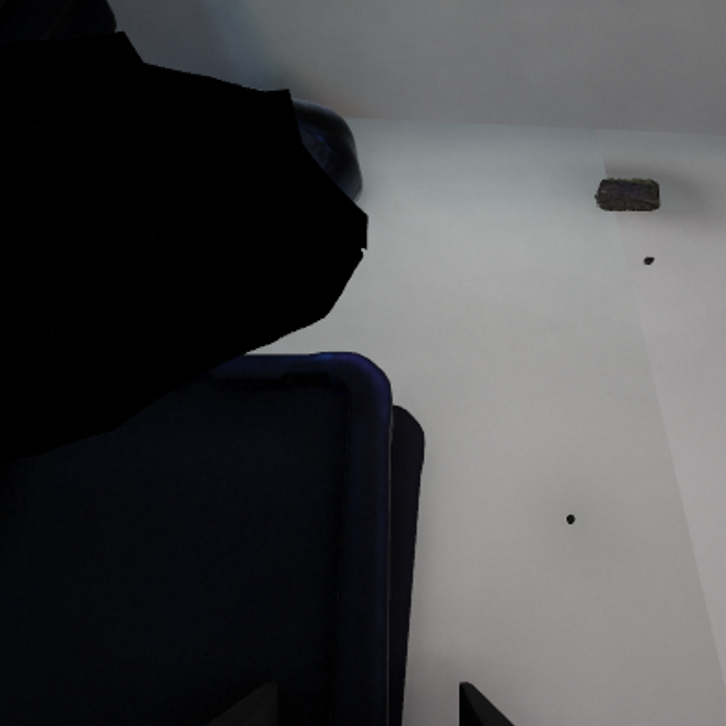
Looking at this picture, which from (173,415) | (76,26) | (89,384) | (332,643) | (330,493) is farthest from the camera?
(76,26)

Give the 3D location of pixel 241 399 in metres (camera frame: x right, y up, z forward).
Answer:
(-0.047, -0.015, 0.151)

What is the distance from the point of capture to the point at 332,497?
128 millimetres

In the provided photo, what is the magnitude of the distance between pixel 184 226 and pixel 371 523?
107 millimetres

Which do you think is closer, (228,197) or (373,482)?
(228,197)

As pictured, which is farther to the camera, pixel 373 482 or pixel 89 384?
pixel 373 482

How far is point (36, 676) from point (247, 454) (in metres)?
0.083

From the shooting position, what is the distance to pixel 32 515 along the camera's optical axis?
13.5 centimetres

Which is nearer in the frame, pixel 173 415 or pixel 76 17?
pixel 173 415

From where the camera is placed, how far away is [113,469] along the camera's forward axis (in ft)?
0.463

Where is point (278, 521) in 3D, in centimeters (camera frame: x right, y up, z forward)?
(-2.8, -5.5, 12.6)

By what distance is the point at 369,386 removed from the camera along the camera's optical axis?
0.439ft

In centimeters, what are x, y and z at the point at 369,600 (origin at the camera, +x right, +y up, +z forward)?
(0.2, -6.7, 9.9)

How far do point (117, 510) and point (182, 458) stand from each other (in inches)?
1.01

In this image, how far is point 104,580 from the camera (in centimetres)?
12.2

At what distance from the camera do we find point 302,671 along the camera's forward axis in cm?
10.3

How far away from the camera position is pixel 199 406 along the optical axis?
0.497 feet

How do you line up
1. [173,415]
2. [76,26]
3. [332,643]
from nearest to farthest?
[332,643] → [173,415] → [76,26]

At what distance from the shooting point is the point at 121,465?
142 millimetres

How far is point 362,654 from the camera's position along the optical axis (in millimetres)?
93

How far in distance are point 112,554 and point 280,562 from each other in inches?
2.20

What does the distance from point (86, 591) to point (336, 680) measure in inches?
3.38
